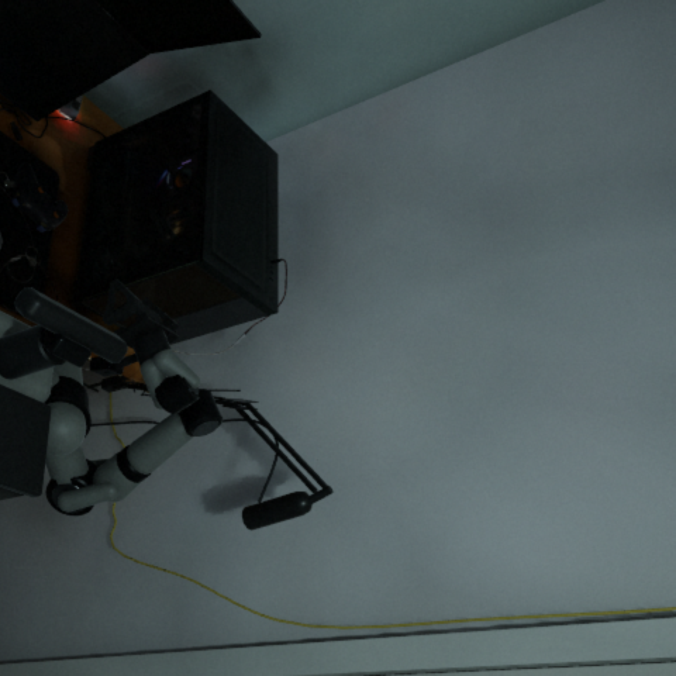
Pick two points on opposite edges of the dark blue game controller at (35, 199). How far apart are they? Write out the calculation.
True size ≈ 13.6 cm
Edges: (15, 177), (59, 224)
Size in pixels = √((59 - 15)² + (224 - 177)²) = 64 px
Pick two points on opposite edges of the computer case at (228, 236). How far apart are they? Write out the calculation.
True size ≈ 51.0 cm
Edges: (183, 340), (269, 146)
Size in pixels = √((269 - 183)² + (340 - 146)²) = 212 px
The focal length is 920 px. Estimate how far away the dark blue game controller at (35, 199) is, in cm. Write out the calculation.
Depth = focal length × true size / size in pixels = 920 × 13.6 / 64 = 195.5 cm
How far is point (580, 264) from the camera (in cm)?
182.9
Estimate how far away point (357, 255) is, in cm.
217.7
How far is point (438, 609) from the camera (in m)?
1.720
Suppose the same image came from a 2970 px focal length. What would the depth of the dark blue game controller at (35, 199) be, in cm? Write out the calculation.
Depth = focal length × true size / size in pixels = 2970 × 13.6 / 64 = 631.1 cm
